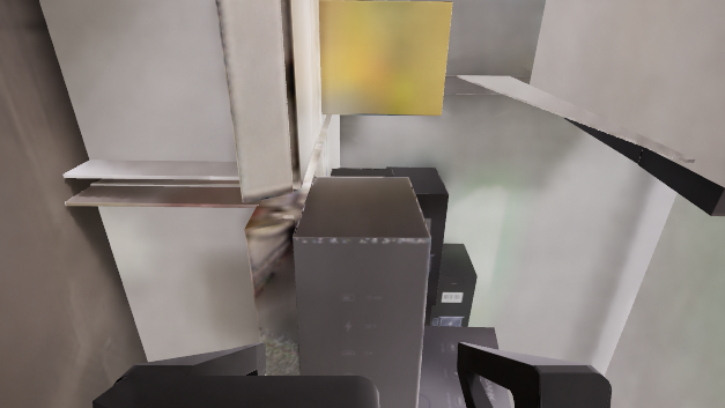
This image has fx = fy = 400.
Taking depth into account, what's the distance between the power bank box @ [345, 238] and the yellow carton @ [381, 38], in metres?
0.202m
In this picture, how far from the camera is the yellow carton @ [381, 38], in metres?
0.331m
farther from camera: the power bank box @ [345, 238] than the surface at [434, 110]? True or false?
false
